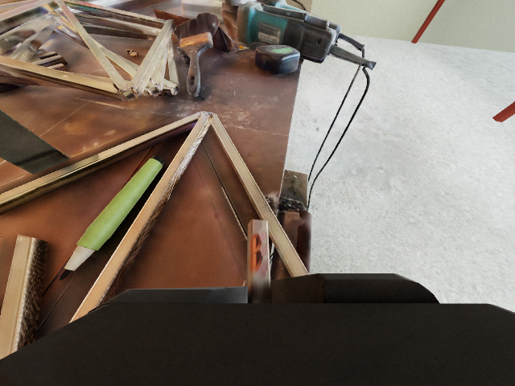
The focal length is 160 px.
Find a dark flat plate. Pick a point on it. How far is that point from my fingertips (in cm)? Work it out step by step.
Where the fingertips would meet: pixel (259, 296), depth ≈ 9.5 cm
Dark flat plate: pixel (22, 151), depth ≈ 16.4 cm
Forward = object depth − fingertip depth = 16.4 − 9.5 = 6.9 cm
Right of the fingertips ≈ -23.9 cm
Down from the fingertips ≈ -10.2 cm
Distance = √(forward² + right² + down²) = √(6.9² + (-23.9)² + (-10.2)²) = 26.9 cm
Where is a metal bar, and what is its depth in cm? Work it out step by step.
Pixel: (260, 251)
Edge pixels: (247, 262), (269, 260)
Size in the image = √((269 − 247)² + (262 − 260)²) = 22 px
Physical size ≈ 1.4 cm
Depth = focal length × physical size / size in the image = 160 × 1.4 / 22 = 10.2 cm
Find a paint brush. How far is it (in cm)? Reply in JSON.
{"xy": [196, 30], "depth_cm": 33.5}
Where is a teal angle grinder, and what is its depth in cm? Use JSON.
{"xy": [240, 25], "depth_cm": 37.0}
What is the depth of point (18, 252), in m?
0.127
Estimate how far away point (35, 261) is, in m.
0.128
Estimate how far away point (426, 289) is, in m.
0.028
